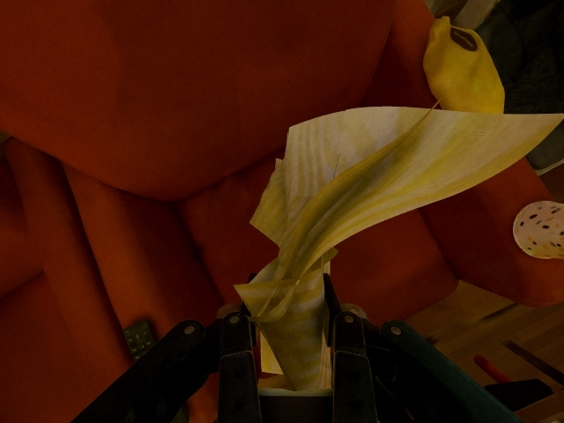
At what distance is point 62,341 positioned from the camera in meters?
0.593

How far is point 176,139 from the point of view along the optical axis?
0.378 meters

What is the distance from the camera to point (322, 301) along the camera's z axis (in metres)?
0.122

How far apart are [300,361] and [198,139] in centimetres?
37.5

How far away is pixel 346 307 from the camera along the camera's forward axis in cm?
11.7

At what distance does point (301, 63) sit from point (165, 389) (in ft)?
1.332

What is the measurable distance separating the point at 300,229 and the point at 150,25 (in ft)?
1.017

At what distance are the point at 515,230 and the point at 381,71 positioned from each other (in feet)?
1.211

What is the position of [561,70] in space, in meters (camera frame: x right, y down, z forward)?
(0.579, -0.293, 0.477)

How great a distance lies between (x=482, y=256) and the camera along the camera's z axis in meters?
0.441

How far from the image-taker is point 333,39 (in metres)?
0.344

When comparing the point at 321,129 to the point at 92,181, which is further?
the point at 92,181

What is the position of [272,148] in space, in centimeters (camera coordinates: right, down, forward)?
(-2.1, -14.5, 53.1)

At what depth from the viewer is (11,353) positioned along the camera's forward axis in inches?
23.49

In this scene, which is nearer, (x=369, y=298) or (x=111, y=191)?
(x=111, y=191)

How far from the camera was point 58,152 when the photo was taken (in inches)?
12.98

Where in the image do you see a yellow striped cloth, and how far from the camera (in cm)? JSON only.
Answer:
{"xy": [323, 205], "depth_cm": 9.9}

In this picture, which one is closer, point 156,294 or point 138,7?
point 138,7

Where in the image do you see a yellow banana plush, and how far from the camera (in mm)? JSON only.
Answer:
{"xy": [467, 73], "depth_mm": 335}
